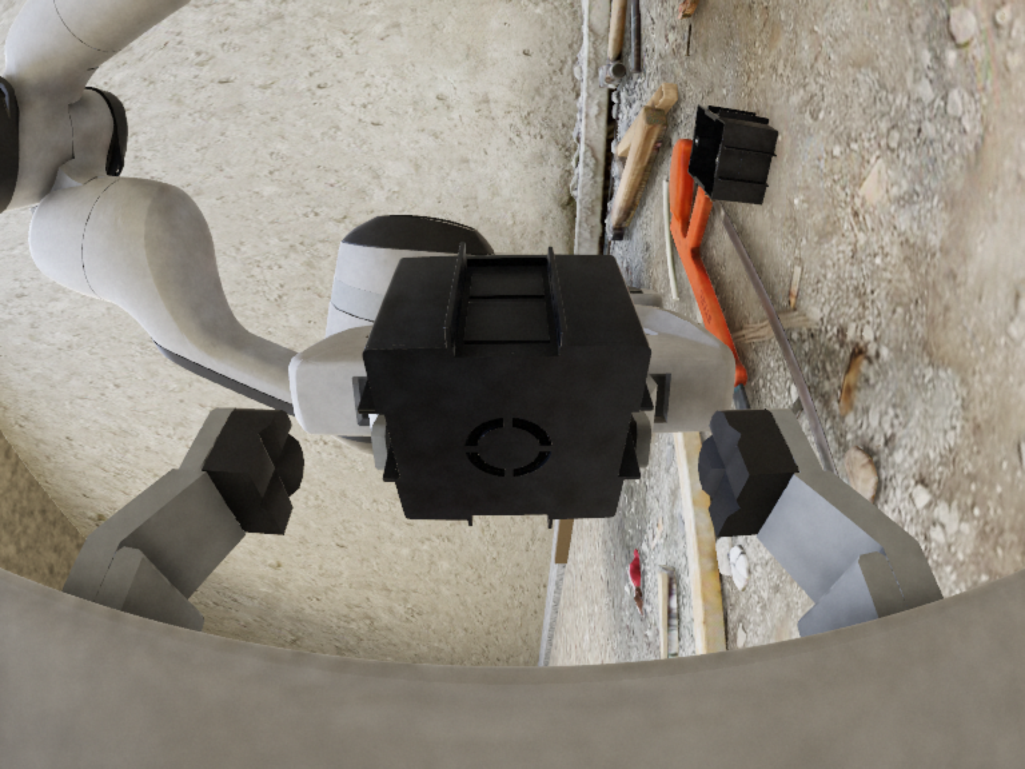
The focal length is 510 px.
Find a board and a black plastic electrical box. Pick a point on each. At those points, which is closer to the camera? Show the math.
Board: pixel (669, 598), depth ≈ 55.1 cm
Black plastic electrical box: pixel (562, 390), depth ≈ 11.5 cm
Depths: 11.5 < 55.1
Answer: black plastic electrical box
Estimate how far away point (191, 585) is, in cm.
7.2
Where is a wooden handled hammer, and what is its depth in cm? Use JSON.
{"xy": [615, 71], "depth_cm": 67.6}
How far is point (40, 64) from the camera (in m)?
0.216
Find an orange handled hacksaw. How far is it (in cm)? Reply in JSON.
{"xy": [682, 191], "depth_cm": 49.4}
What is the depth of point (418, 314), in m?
0.118
